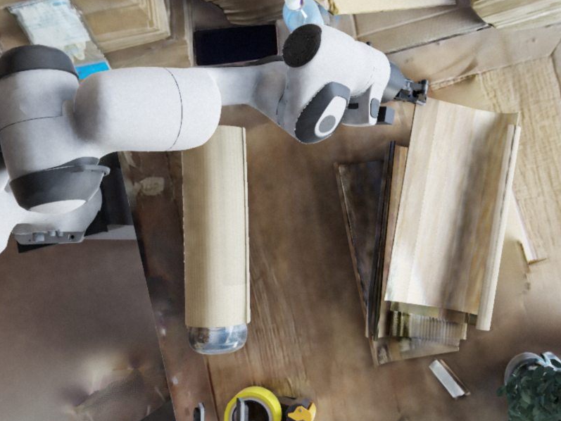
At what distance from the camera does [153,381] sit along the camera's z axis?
6.560ft

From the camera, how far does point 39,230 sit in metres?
1.293

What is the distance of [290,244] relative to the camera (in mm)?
1288

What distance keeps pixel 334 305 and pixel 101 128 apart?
679 millimetres

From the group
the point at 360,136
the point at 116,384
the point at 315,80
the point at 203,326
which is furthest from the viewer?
the point at 116,384

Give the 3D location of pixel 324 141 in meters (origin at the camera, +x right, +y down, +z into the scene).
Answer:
(0.091, -0.143, 1.285)

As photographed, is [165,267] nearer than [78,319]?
Yes

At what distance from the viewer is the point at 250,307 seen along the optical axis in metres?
1.297

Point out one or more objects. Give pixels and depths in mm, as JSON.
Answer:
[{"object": "yellow tape dispenser", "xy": [268, 400], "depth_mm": 1227}, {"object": "long beige tube", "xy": [217, 334], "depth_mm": 1185}, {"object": "rectangular sheet", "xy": [450, 208], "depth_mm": 1177}]

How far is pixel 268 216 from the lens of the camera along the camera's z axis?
1.300m

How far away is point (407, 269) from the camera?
115.8cm

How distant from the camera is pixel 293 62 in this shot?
2.963ft

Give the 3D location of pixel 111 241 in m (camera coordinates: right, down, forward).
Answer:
(-0.555, 0.103, 2.051)

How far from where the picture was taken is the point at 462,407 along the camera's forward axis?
1205 mm

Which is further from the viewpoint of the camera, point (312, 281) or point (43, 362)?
point (43, 362)

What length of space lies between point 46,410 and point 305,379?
1189 millimetres

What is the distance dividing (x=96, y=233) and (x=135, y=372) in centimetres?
81.6

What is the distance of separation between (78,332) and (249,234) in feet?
3.352
